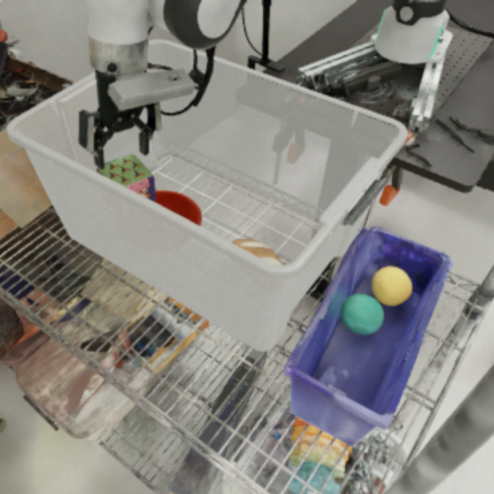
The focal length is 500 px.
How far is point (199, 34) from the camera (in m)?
0.683
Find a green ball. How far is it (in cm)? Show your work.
Position in the image: (355, 310)
Edges: (341, 314), (383, 314)
Apparent size = 383 - 341 = 42 px
True size ≈ 6.6 cm
Depth = focal length · true size / apparent size = 500 · 6.6 / 42 = 78.6 cm
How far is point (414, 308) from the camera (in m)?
0.857
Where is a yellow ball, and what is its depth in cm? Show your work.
Position in the image: (398, 291)
Edges: (391, 265), (391, 305)
Apparent size = 305 - 265 = 40 px
True size ≈ 6.7 cm
Depth = focal length · true size / apparent size = 500 · 6.7 / 40 = 83.8 cm
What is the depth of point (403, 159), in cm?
107.3
